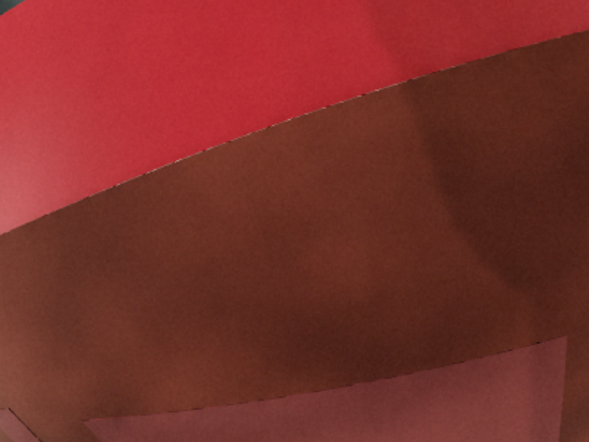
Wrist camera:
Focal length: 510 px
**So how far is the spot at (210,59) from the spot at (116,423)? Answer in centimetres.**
about 4.8 centimetres

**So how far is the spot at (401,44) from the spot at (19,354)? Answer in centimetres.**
about 5.4 centimetres

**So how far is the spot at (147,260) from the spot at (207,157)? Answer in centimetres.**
about 1.3 centimetres

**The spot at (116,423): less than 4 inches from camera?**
yep

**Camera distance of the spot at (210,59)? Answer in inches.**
about 1.6 inches

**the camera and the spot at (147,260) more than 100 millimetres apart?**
nope

